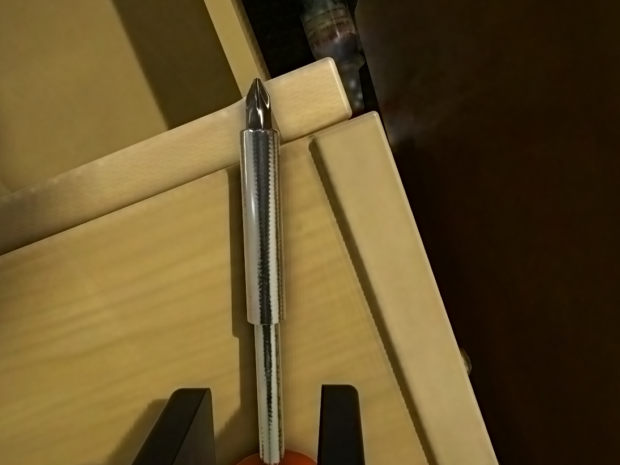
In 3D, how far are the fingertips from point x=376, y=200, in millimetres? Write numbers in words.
sixty millimetres

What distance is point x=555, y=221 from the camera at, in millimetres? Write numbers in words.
two hundred forty-one millimetres

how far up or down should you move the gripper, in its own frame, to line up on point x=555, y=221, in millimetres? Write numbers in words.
twelve millimetres up

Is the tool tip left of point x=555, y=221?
yes

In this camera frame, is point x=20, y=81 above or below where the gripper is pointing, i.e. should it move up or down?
up

